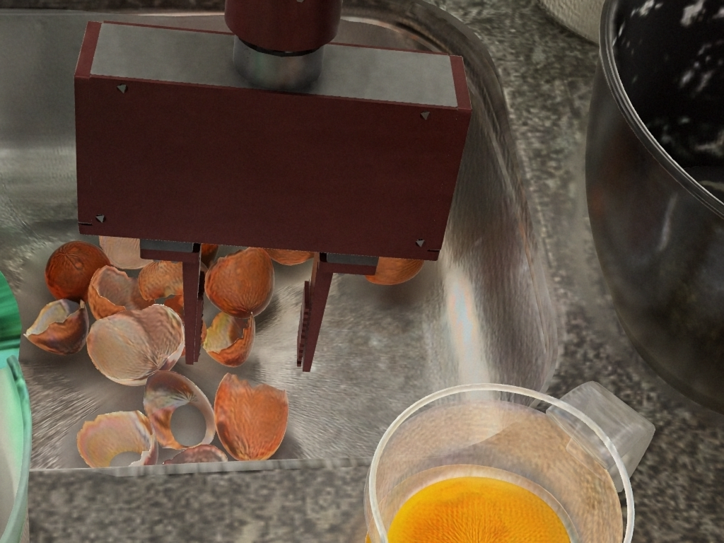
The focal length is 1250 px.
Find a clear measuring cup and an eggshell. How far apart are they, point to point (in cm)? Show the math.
Clear measuring cup: pixel (584, 477), depth ≈ 48.3 cm
Eggshell: pixel (178, 392), depth ≈ 74.0 cm
Gap across the image ≈ 19.5 cm
Depth gap = 74.0 − 48.3 = 25.7 cm
Straight-line distance = √(gap across the image² + depth gap²) = √(19.5² + 25.7²) = 32.3 cm
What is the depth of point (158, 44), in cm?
51.8
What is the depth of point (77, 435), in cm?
69.9
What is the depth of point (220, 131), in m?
0.51
